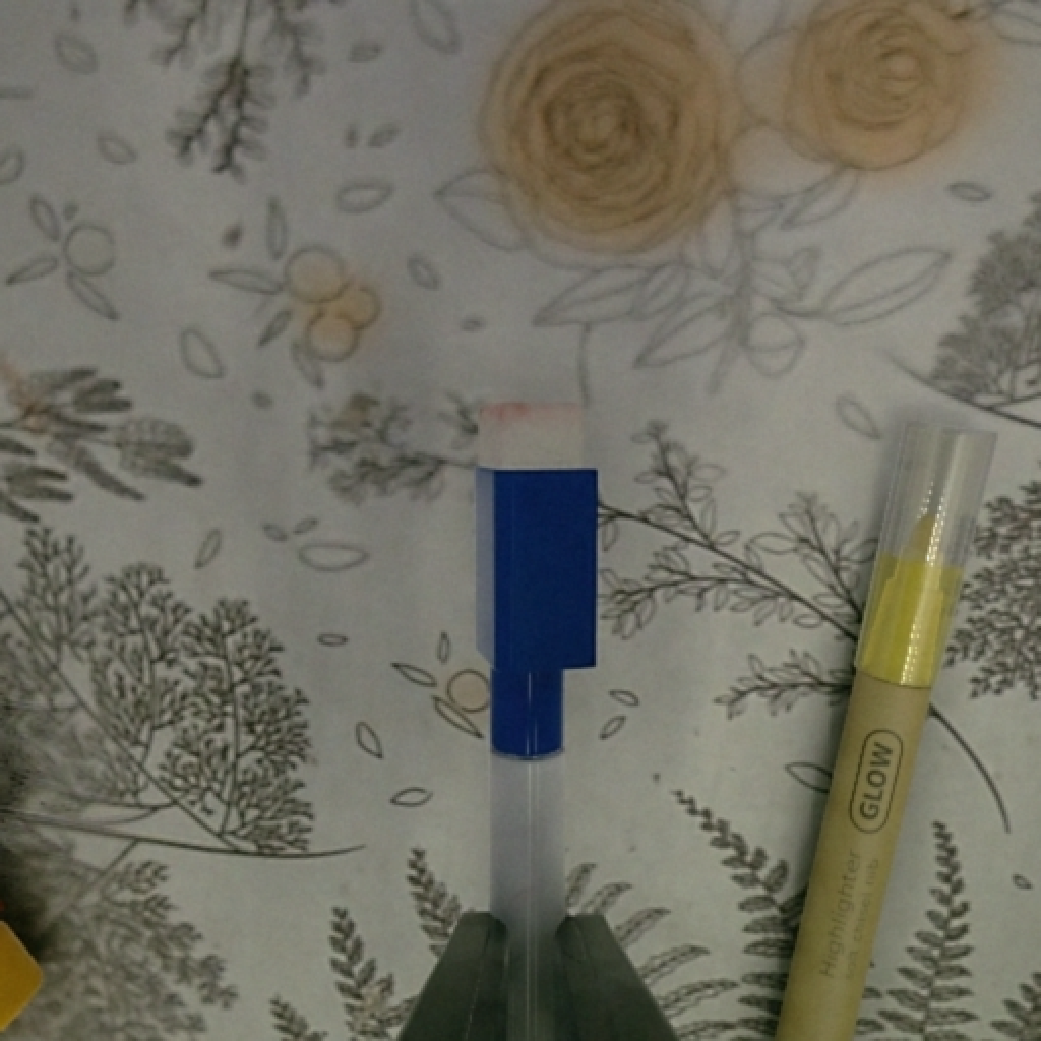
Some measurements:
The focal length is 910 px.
Next: overall length of the yellow cylinder at (x=899, y=647). I need it in cm. Tell me briefly.
Somewhere around 3.9 centimetres.
Which is the more distant of the white pen at (x=525, y=795) and the yellow pen at (x=865, y=861)? Tell me briefly.
That's the yellow pen.
how long is the blue pen cap at (x=535, y=596)
I need it in cm. Tell me briefly.
I'd say 4.0 centimetres.
